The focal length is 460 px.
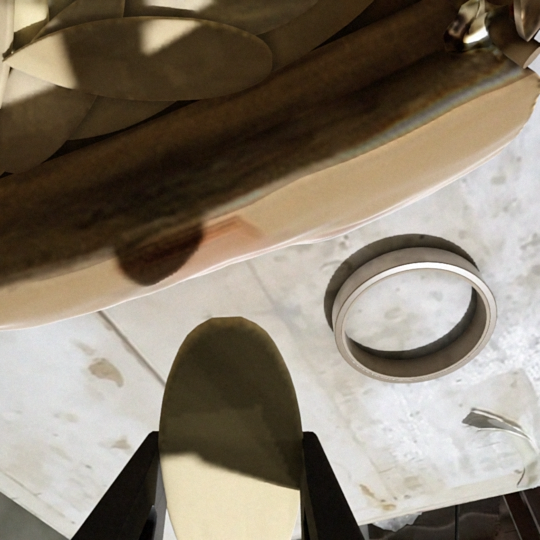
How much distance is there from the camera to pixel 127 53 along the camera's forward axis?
187 mm

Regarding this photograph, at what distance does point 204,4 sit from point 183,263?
4.06 inches

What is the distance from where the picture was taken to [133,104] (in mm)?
219

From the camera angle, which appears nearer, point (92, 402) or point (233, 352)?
point (233, 352)

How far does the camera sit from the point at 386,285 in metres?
0.284

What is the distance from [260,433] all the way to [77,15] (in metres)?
0.174

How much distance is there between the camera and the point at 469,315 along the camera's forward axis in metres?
0.296

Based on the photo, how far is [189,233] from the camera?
0.505 ft

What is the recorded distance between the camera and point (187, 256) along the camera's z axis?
164 mm

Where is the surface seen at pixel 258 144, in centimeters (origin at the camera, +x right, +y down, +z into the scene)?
(-0.4, -4.3, 15.8)

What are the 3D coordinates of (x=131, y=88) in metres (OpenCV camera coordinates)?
(-0.059, -0.077, 0.196)

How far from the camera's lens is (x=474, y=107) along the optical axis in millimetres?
130

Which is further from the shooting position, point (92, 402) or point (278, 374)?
point (92, 402)

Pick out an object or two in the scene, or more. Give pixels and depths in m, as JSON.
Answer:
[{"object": "oval board", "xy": [146, 55], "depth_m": 0.188}, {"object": "tape scrap", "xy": [512, 438], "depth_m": 0.357}, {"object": "tape roll", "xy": [356, 287], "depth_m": 0.266}]

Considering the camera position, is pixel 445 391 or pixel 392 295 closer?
pixel 392 295

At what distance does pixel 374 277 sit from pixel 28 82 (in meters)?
0.193

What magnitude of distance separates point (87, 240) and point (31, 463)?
32.3cm

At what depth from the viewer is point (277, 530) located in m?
0.117
